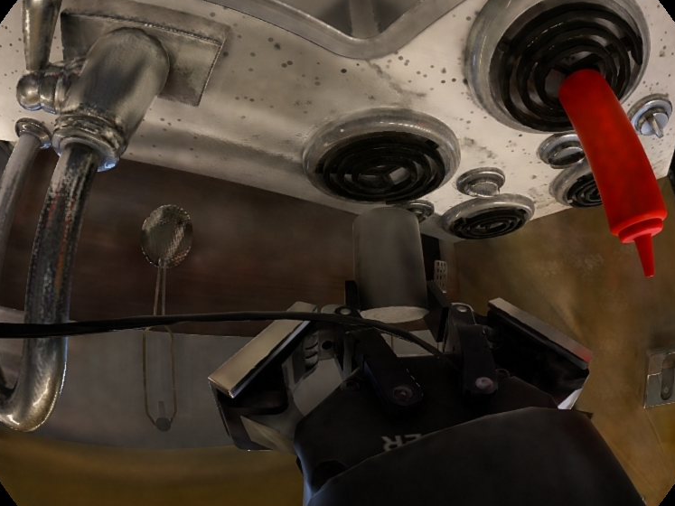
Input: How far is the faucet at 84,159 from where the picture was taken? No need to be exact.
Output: The camera is 7 cm from the faucet at 84,159.
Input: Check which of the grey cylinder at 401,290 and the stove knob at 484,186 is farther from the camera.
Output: It would be the stove knob.
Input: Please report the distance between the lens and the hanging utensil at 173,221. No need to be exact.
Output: Depth: 16 cm.
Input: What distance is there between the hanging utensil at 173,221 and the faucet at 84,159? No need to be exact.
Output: Around 9 cm.
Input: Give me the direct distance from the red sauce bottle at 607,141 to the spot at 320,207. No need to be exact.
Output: Somewhere around 28 cm.
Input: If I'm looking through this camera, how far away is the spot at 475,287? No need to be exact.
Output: Its depth is about 42 cm.
